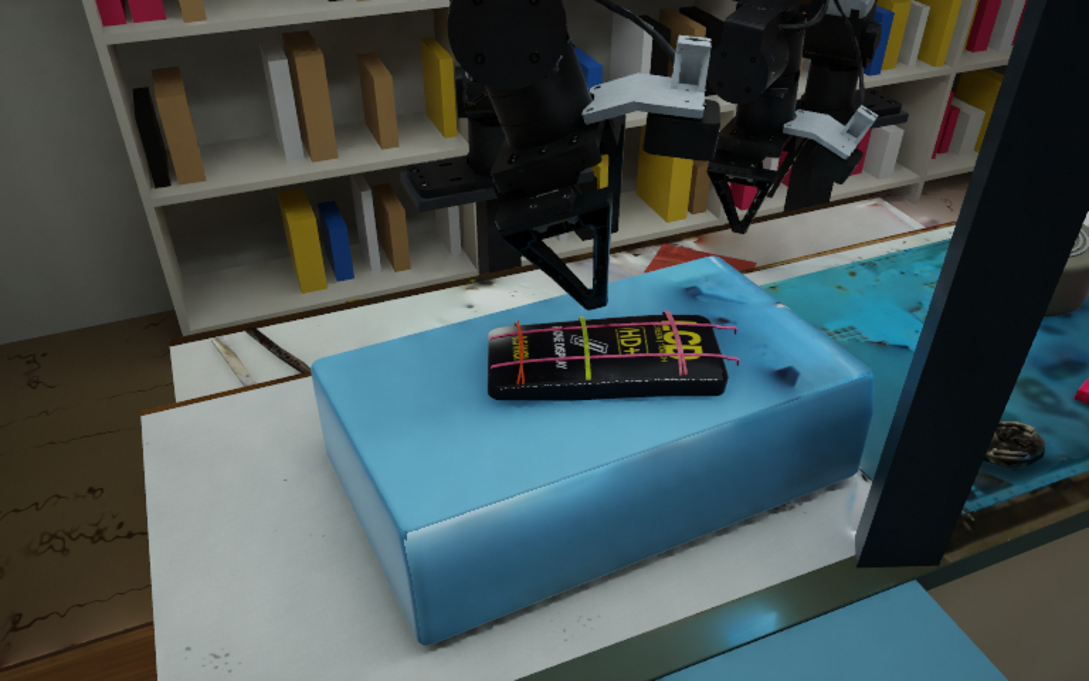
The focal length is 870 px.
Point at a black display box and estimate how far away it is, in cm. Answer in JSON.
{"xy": [694, 369], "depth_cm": 57.4}
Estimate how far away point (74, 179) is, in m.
1.936
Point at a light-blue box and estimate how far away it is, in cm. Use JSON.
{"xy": [455, 487], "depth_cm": 50.8}
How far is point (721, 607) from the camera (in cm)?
54.8
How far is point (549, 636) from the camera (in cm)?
53.4
